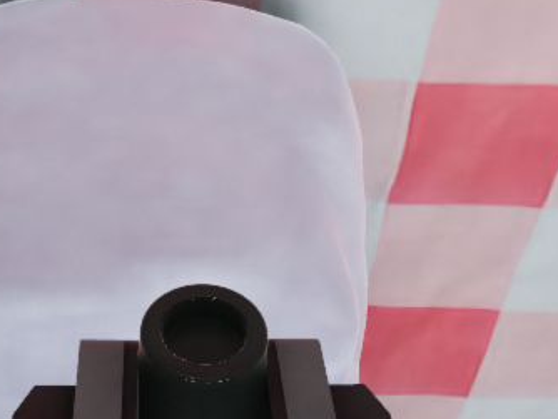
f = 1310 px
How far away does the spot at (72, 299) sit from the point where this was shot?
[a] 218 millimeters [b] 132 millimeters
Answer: [a]
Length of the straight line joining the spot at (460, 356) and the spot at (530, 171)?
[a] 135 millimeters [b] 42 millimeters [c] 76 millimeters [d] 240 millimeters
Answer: [c]
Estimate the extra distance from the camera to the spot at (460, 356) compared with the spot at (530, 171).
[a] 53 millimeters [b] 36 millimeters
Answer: [a]
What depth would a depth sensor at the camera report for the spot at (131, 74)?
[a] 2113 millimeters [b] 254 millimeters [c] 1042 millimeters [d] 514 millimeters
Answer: [b]
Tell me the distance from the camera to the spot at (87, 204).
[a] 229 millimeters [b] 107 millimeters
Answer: [a]
